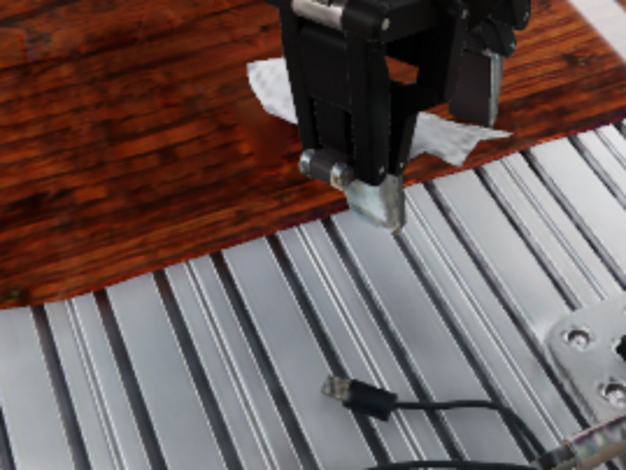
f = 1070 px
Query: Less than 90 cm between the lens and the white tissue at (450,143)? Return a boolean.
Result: true
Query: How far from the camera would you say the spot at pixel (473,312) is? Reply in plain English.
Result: 69.4 cm.
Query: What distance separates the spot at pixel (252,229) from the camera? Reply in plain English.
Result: Depth: 76.1 cm.
